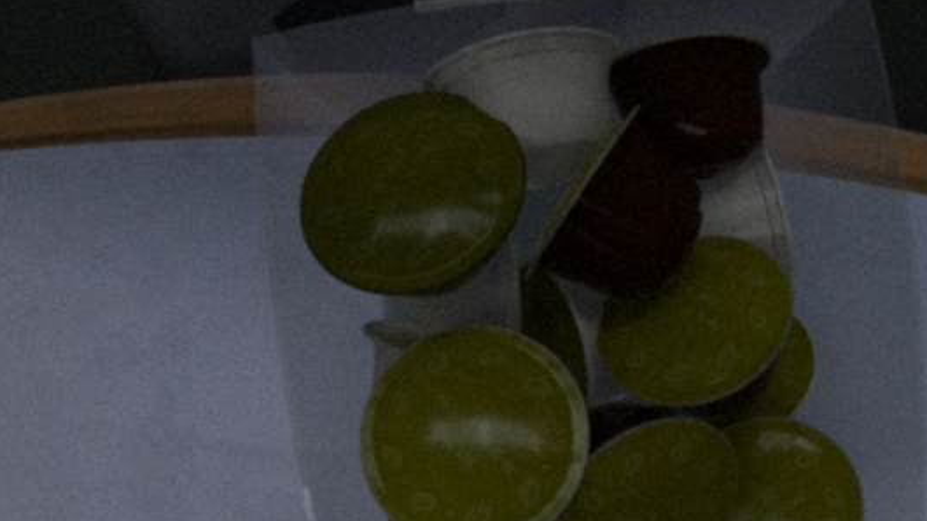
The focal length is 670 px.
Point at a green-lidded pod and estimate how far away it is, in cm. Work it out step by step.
Position in the image: (443, 450)
Edges: (360, 439), (589, 439)
Apparent size = 589 − 360 = 229 px
Real size ≈ 5.6 cm
Distance from the camera = focal length × real size / apparent size = 670 × 5.6 / 229 = 16.4 cm
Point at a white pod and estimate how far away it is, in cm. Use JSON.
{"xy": [520, 76], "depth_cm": 15.2}
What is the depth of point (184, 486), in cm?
24.6
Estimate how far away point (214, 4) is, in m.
0.604
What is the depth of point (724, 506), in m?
0.179
